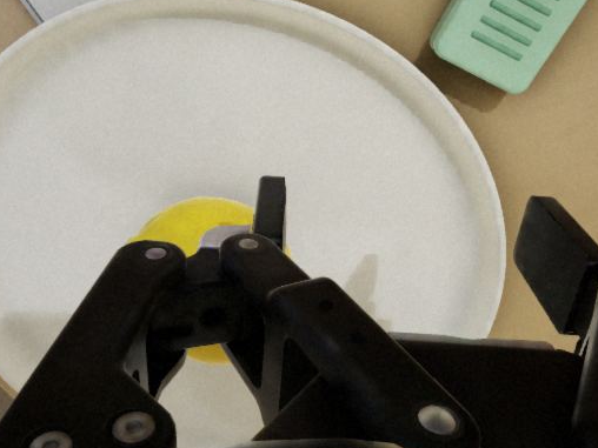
Q: What's the fingertip-to-target distance if the target is the spot at pixel (340, 1)? Answer in mm.
A: 100 mm
Q: Is the separation between the spot at pixel (72, 295) and the tool tip below 360 mm? Answer yes or no.
A: yes
Q: How far does the arm still need to advance before the fingertips are even with the spot at pixel (320, 182)? Answer in mm.
A: 81 mm
Q: To get my fingers lined up with the spot at pixel (320, 182), which way and how far do I move sideways? Answer in mm.
A: left 21 mm
